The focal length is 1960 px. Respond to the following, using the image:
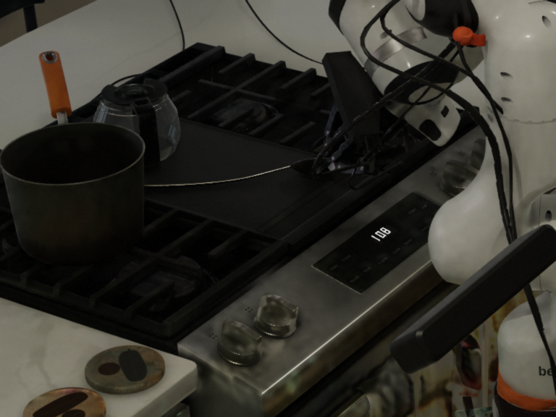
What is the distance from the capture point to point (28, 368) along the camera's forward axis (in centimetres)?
240.1

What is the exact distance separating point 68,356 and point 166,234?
36.5cm

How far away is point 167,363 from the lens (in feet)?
7.841

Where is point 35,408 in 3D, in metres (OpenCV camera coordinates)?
(-0.284, 0.235, 2.300)

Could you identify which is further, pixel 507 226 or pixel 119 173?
pixel 119 173

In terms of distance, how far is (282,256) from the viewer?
2601 millimetres

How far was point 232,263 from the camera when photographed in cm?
265.4

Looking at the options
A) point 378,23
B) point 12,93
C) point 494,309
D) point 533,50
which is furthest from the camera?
point 12,93

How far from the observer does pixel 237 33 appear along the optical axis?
3.327m

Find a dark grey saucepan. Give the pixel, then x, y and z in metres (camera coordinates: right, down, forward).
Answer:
(85,182), at (-0.244, -0.033, 2.483)

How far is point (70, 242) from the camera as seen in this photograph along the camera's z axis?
8.294 ft

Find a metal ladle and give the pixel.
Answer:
[306,164]

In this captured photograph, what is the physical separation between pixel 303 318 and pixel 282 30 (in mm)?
952

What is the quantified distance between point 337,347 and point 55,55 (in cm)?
62.7

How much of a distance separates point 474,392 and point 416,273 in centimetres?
29.1

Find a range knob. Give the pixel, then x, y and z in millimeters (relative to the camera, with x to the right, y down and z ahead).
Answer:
(239, 344), at (-47, 167, 2395)

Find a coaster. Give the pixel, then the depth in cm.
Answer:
(118, 372), 236.0 cm

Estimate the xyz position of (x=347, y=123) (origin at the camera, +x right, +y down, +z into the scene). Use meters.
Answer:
(0.091, -0.110, 2.543)

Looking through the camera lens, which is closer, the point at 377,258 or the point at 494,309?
the point at 494,309

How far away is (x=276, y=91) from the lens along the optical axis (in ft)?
10.273

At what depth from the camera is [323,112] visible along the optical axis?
2947mm

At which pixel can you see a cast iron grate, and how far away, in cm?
[154, 259], 256.3 cm
